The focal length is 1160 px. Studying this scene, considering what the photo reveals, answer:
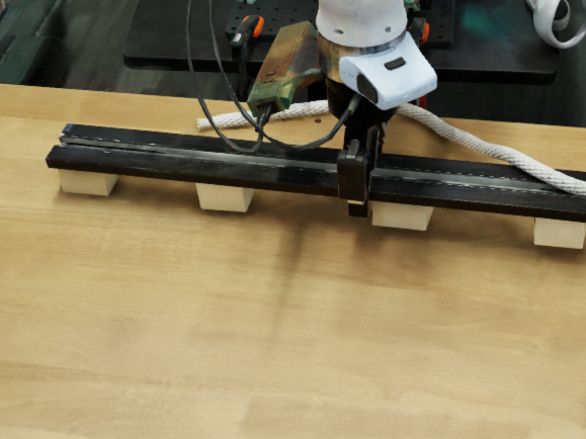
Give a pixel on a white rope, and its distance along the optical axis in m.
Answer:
[519,159], 1.219 m

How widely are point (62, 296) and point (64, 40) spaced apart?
5.856 feet

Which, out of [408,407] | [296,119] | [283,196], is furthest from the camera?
[296,119]

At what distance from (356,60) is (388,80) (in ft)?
0.124

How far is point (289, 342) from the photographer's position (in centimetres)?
117.5

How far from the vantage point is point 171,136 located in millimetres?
1330

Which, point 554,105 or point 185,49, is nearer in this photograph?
point 185,49

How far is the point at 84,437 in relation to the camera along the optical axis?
1.105 m

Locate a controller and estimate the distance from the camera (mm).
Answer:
(546,7), 1471 mm

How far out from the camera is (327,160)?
4.171 feet

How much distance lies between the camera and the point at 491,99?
2633 millimetres

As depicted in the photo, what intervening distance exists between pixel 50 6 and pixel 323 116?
1784mm

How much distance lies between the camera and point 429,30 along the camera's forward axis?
1549 mm

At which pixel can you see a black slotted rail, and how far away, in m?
(429, 185), 1.223 m

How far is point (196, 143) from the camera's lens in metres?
1.316

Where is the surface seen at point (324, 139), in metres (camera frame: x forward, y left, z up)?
(1.091, -0.030, 0.076)

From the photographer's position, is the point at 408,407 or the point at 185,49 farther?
the point at 185,49

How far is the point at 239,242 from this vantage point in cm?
128.7

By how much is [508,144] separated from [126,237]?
1.531 feet

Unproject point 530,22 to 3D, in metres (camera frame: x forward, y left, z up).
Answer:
(1.570, -0.326, 0.270)
